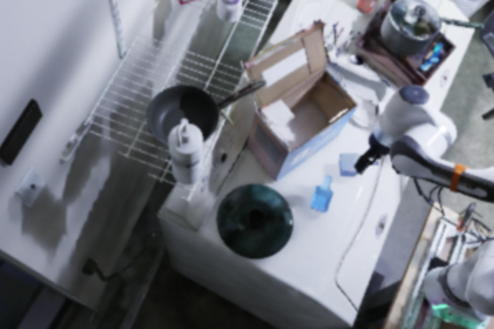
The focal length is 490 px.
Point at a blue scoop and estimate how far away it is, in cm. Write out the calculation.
Pixel: (319, 204)
Endpoints: (317, 210), (329, 176)
Size in the image = sqrt((329 - 317)^2 + (210 - 176)^2) = 36 px
True size: about 11.7 cm
Distance from the camera = focal length * true size / size in the image = 490 * 11.7 / 36 = 159.2 cm
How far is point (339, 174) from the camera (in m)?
1.68
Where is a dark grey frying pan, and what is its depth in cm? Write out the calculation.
Pixel: (191, 101)
Endpoints: (205, 91), (208, 138)
Size in the image = sqrt((208 - 205)^2 + (138 - 91)^2) = 47 px
True size: about 13.2 cm
Distance from the camera = focal length * true size / size in the image = 490 * 13.2 / 47 = 137.6 cm
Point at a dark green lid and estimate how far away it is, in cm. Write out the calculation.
Pixel: (252, 229)
Endpoints: (216, 221), (293, 221)
Size in the image = 293 - 216 = 77 px
True size: about 24.4 cm
Distance from the camera = focal length * true size / size in the image = 490 * 24.4 / 77 = 155.3 cm
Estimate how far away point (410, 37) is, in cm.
176.1
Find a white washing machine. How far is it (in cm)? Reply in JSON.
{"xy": [350, 269], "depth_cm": 156.4}
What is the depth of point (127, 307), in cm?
224.9
